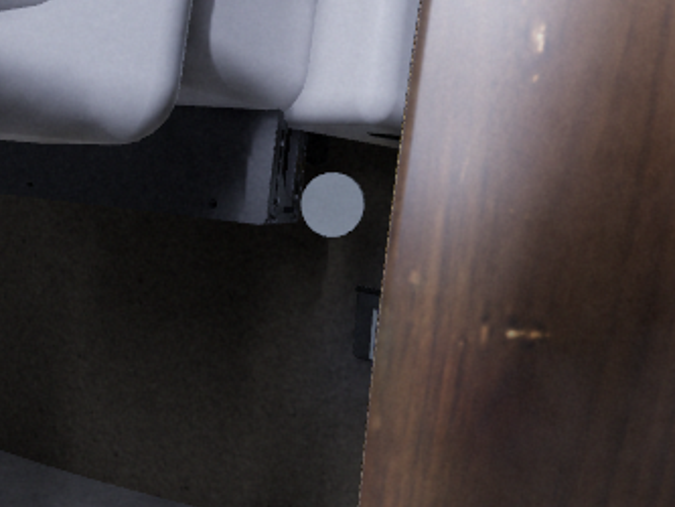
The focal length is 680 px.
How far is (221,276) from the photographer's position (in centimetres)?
112.8

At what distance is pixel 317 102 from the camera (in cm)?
65.8

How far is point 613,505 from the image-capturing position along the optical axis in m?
0.19

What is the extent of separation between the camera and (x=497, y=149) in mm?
186

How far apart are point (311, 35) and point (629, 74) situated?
520 millimetres

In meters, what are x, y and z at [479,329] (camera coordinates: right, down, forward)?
(0.040, 0.022, 0.190)

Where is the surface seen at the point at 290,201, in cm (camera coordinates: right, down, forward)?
(-5.3, -5.8, 77.2)

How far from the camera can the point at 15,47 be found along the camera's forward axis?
357 mm

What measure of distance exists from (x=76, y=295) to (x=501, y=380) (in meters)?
1.13

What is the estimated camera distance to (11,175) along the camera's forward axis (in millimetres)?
749

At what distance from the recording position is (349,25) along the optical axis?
629 mm

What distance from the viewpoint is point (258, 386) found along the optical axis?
113.0 cm

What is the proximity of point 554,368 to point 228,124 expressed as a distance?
558 millimetres

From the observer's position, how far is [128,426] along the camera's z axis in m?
1.19

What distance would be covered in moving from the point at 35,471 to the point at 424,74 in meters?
1.28

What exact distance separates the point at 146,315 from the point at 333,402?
14.15 inches

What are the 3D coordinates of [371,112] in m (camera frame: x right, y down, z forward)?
(0.031, -0.132, 0.627)

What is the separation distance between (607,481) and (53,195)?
70.0cm
